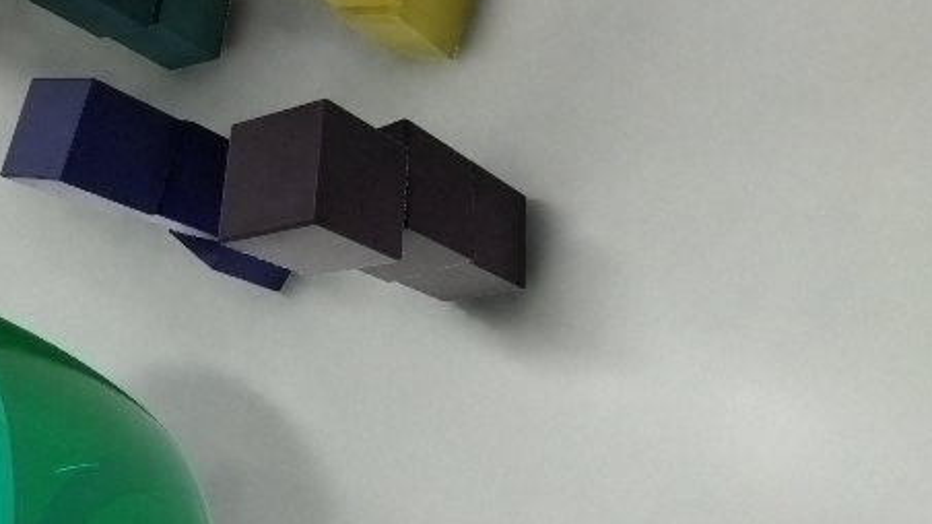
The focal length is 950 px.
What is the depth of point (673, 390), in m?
0.215
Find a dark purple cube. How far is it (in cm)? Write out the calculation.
Location: (320, 180)
Endpoints: (224, 181), (406, 193)
Size in the image = sqrt((406 - 224)**2 + (193 - 181)**2) = 182 px
Real size ~ 3.5 cm
Depth = focal length * real size / size in the image = 950 * 3.5 / 182 = 18.3 cm
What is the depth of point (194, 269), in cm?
30.3
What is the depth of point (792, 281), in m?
0.208
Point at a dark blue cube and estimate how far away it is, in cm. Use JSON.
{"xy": [120, 135], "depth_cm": 22.5}
